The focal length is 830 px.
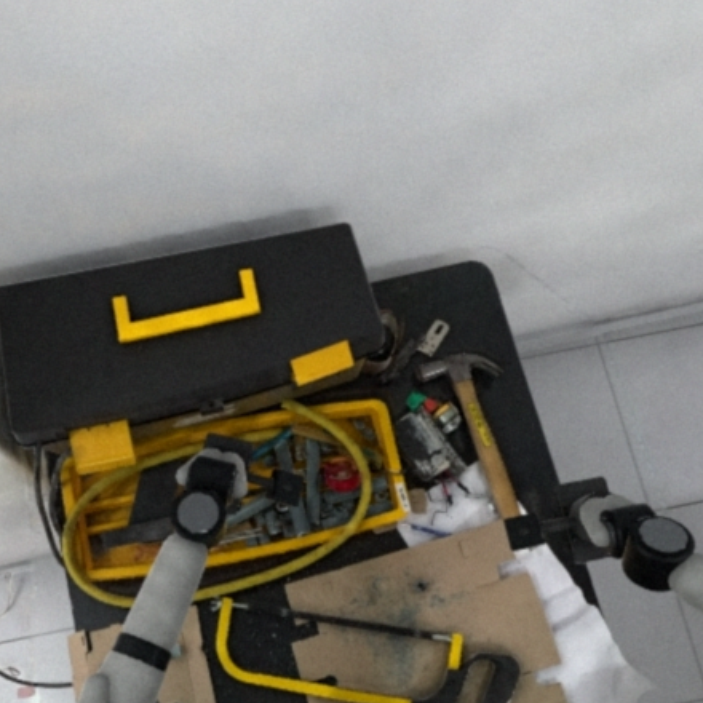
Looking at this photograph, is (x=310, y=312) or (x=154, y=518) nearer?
(x=310, y=312)

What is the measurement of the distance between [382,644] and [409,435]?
31.3 cm

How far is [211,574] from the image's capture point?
120.3 cm

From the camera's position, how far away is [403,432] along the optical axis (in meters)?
1.260

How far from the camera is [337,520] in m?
1.227

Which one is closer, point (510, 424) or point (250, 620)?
point (250, 620)

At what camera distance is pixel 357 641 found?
1189 mm

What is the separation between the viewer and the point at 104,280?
1.088 meters

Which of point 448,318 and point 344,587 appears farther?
point 448,318

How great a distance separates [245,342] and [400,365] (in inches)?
13.30

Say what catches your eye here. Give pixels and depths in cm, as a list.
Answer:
- paper sheet (593,668): 120.6 cm
- yellow hacksaw (456,670): 116.8 cm
- yellow hose (344,531): 118.7 cm
- black toolbox (90,389): 103.6 cm

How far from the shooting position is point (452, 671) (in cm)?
116.6

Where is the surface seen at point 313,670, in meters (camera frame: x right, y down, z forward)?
(-0.056, 0.467, 1.169)

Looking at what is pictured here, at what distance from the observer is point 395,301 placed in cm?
138.0

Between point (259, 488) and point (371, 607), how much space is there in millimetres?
246

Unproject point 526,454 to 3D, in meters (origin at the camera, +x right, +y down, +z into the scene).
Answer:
(0.268, 0.166, 1.312)

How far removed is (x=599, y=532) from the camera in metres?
0.953

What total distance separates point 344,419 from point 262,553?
0.252m
